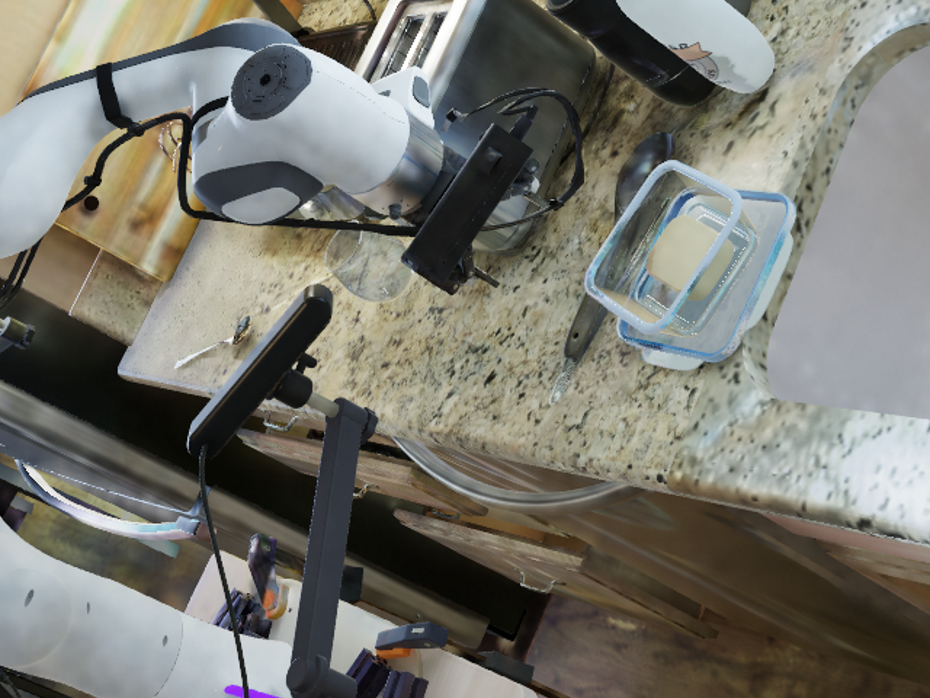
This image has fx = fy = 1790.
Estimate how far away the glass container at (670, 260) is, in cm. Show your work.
True size: about 15.6 cm
Edge pixels: (629, 323), (722, 183)
Apparent size = sqrt((722 - 629)^2 + (323 - 183)^2) = 168 px
Distance = focal length * true size / apparent size = 1790 * 15.6 / 168 = 166.2 cm
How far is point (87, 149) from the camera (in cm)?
156.9
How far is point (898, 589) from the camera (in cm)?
176.9
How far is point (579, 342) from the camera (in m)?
1.784
